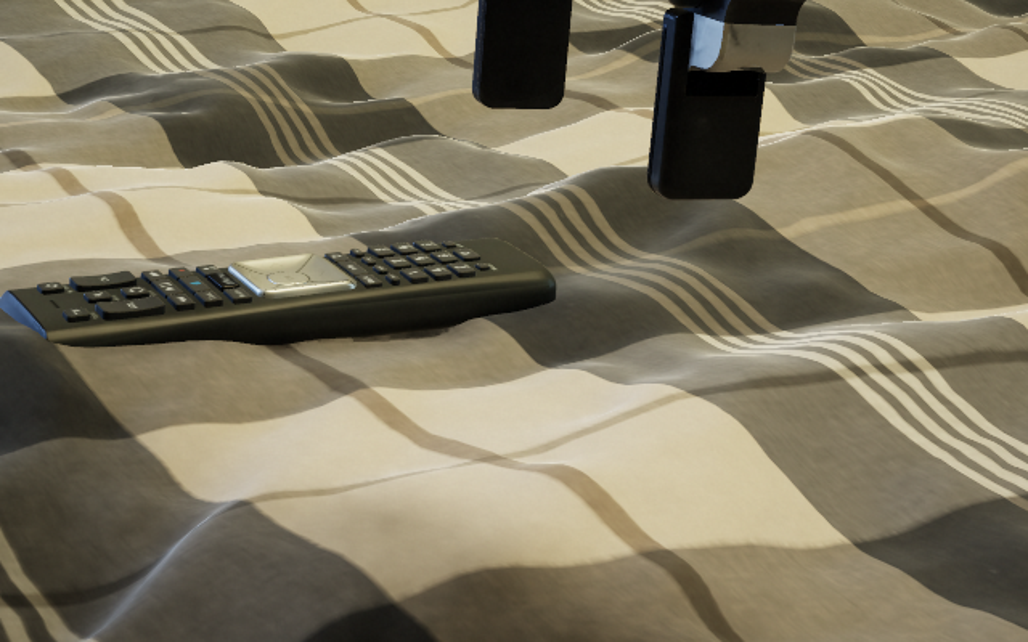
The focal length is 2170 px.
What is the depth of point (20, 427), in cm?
61.7
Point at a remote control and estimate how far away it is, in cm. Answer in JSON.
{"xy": [227, 304], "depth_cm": 70.1}
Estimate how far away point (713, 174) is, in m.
0.434
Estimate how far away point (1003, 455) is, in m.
0.664
